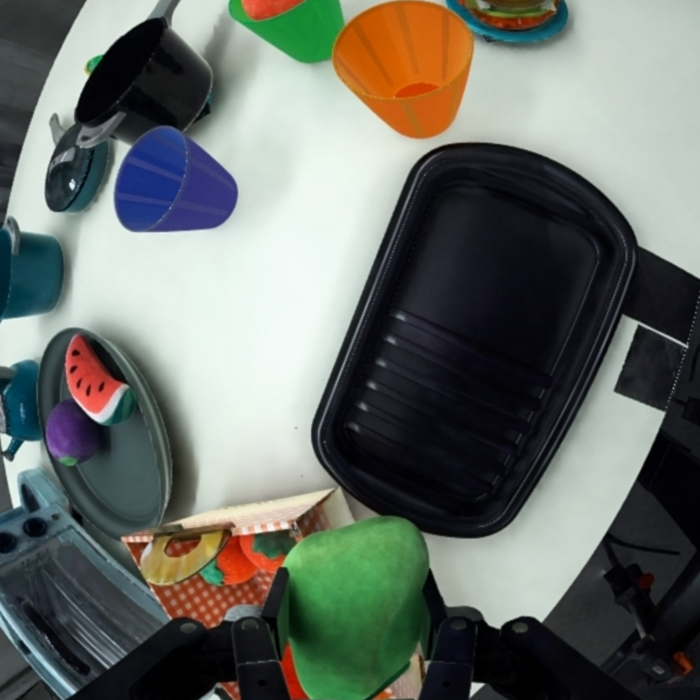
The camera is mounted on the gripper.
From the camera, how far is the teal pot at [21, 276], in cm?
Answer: About 30.2 centimeters from the camera.
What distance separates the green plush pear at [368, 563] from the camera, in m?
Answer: 0.110 meters from the camera.
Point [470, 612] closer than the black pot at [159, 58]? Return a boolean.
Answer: true
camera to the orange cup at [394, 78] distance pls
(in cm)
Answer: The orange cup at [394, 78] sits about 21.6 centimeters away.
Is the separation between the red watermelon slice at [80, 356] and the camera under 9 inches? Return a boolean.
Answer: false
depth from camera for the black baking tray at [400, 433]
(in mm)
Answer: Around 258 millimeters.
